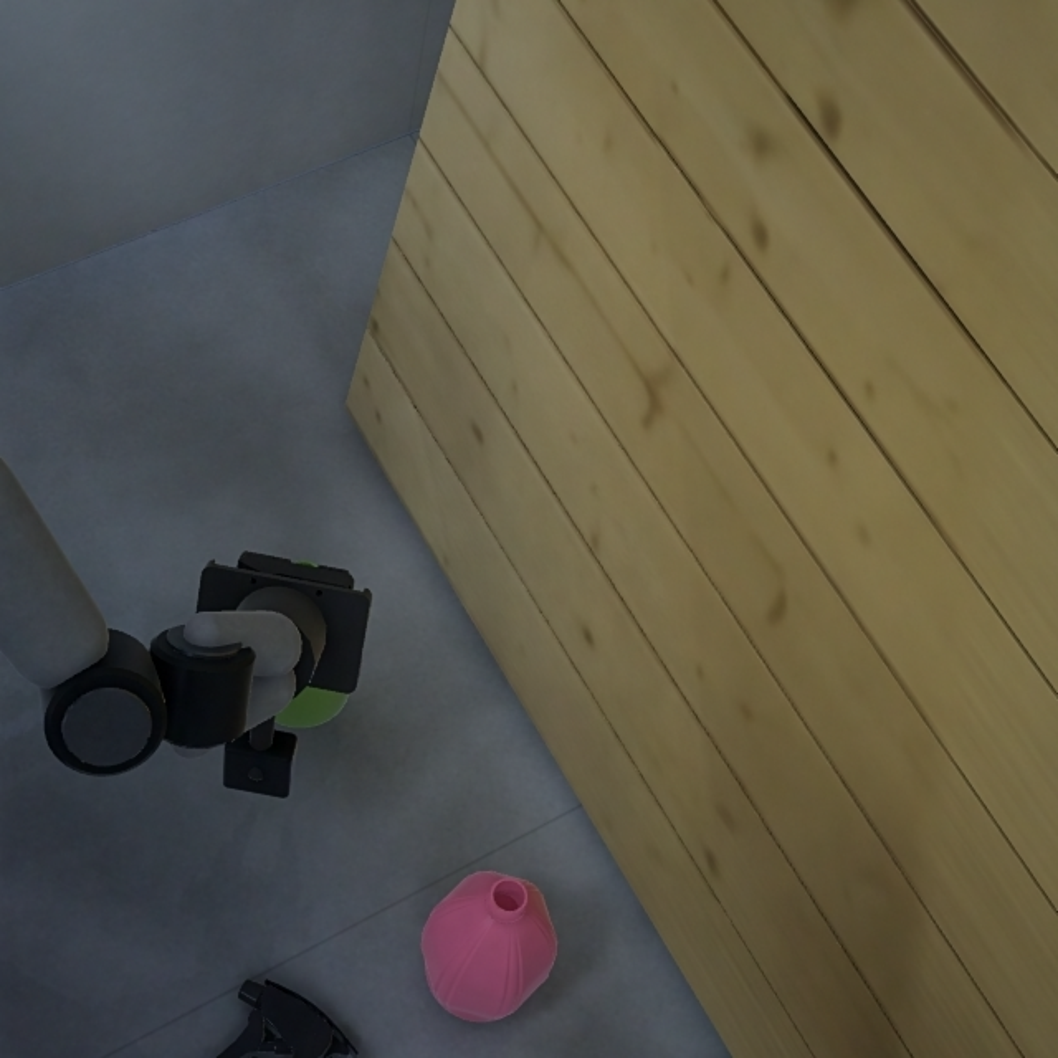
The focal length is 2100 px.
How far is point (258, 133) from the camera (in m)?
1.668
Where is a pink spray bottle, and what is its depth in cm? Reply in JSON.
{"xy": [483, 943], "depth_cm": 130.3}
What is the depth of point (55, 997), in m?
1.359
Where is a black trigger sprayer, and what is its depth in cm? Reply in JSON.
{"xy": [295, 1030], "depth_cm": 135.1}
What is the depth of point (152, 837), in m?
1.426
